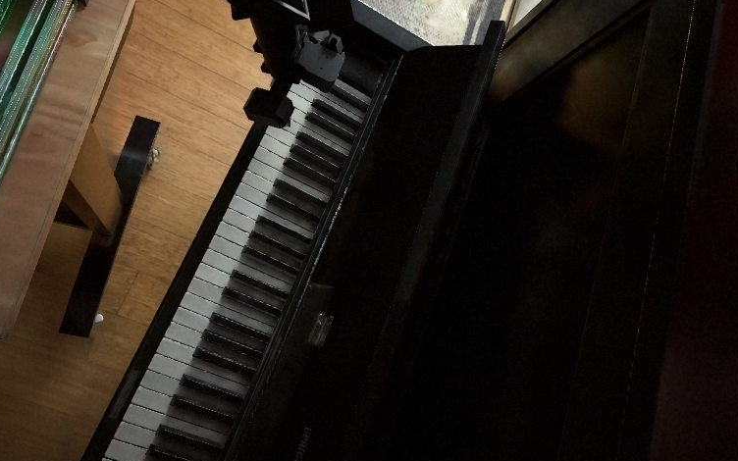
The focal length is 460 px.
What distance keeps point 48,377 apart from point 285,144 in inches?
39.10

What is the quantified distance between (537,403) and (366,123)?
56.9 cm

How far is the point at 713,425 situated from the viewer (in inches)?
9.67

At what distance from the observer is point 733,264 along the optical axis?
0.276 meters

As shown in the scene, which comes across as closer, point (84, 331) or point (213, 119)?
point (84, 331)

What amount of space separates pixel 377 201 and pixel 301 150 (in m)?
0.178

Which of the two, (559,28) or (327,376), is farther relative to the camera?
(559,28)

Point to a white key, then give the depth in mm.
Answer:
[130, 456], 620 mm

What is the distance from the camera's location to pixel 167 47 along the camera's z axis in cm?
150.9

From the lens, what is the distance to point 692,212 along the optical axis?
0.272m

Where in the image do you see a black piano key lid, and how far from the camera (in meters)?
(429, 148), 0.701 meters

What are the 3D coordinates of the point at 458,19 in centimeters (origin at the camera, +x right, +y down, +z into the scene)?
(37.5, -88.4, 194.0)

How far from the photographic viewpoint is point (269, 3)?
511 millimetres

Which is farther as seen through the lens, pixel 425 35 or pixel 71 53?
pixel 425 35

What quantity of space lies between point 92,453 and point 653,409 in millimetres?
679

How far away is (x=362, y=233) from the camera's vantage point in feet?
2.224

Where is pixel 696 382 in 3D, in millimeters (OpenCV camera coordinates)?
(174, 81, 247)

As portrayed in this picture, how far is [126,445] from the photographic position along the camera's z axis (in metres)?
0.621

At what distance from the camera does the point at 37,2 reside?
664mm
